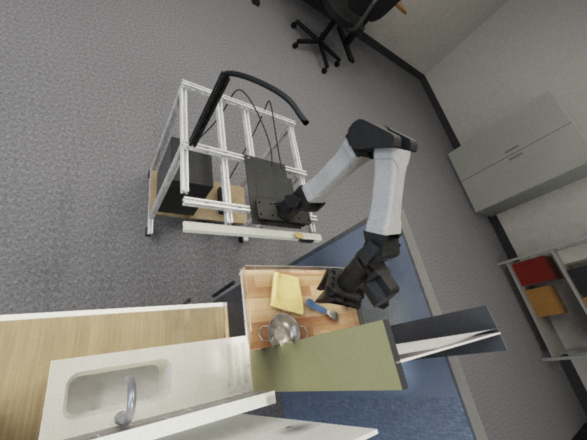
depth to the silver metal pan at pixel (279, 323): 0.76 m
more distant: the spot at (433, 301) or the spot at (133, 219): the spot at (133, 219)
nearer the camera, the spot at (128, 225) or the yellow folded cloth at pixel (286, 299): the yellow folded cloth at pixel (286, 299)
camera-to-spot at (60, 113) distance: 1.29 m
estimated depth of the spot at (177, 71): 1.80 m
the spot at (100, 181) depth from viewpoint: 1.25 m
